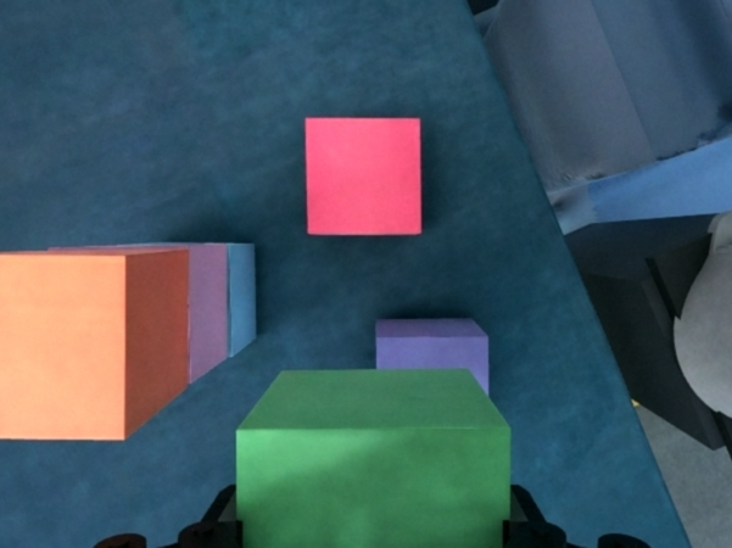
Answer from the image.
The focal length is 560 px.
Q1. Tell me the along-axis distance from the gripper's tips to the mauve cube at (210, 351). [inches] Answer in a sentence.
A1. Counting only the direction the gripper points, the mauve cube at (210, 351) is ahead of the jaw tips by 5.1 in.

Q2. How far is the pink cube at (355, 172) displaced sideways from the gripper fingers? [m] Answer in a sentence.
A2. The off-center distance of the pink cube at (355, 172) from the gripper centerline is 0.014 m to the left.

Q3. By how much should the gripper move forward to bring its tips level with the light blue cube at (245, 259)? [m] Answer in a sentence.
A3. In the pointing direction, the distance still to close between the jaws and the light blue cube at (245, 259) is 0.204 m.

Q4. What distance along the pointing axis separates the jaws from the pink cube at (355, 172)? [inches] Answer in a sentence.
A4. Moving straight along its axis, the tool tip reaches the level of the pink cube at (355, 172) after 6.4 in.

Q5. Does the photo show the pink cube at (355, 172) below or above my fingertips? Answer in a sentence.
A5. The pink cube at (355, 172) appears above the fingertips in the photo.

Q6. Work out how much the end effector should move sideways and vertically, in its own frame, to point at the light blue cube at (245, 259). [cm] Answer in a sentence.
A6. The sideways and vertical offset from the gripper's axis to the light blue cube at (245, 259) is 9.2 cm to the left and 7.1 cm up.

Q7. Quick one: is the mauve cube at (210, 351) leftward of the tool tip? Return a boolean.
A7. true

